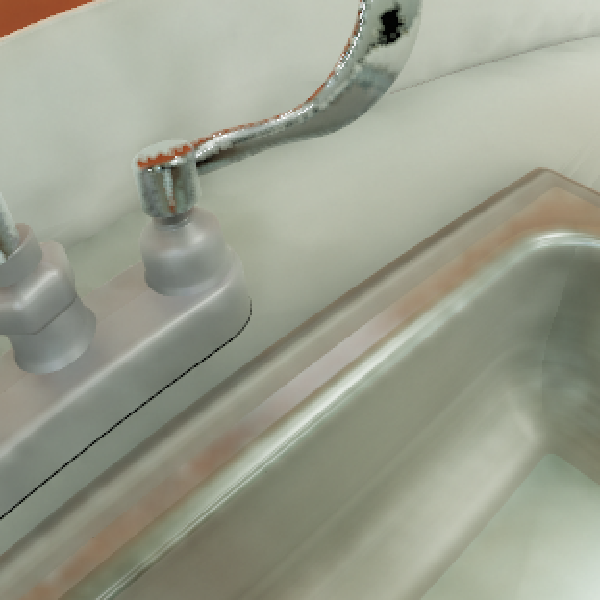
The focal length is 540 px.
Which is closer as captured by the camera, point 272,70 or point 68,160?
point 68,160

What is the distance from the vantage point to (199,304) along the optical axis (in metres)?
0.171

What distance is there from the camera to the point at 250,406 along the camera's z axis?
16.3cm

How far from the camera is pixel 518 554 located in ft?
0.715

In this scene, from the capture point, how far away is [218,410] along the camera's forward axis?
0.533 feet

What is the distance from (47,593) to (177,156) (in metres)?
0.127

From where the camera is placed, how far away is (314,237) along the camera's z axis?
228mm

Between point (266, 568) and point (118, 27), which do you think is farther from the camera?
point (118, 27)

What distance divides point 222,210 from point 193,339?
9.5cm

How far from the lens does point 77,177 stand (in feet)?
0.757

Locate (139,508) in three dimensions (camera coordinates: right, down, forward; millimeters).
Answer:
(-47, 58, 140)

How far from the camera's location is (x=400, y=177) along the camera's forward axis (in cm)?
26.0

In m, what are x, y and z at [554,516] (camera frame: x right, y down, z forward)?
(0.126, 0.106, 0.229)

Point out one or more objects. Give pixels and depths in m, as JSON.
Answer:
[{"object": "faucet handle", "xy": [168, 195], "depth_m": 0.152}]

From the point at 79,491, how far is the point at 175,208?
0.293 feet

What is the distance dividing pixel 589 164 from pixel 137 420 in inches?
10.47

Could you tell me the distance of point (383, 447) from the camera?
0.677ft

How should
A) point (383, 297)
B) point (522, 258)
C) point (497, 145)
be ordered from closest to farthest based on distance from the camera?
point (383, 297), point (522, 258), point (497, 145)
